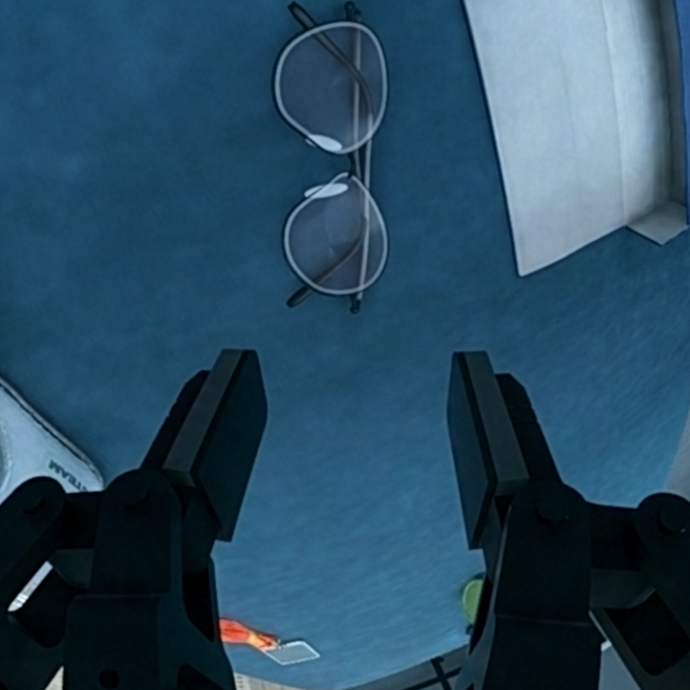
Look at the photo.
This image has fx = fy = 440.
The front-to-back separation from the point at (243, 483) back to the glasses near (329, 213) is 0.09 m.
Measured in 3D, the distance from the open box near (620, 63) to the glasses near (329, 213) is 0.18 m.
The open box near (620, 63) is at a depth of 0.17 m.
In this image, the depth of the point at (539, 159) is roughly 0.19 m.
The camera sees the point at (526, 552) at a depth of 0.05 m.
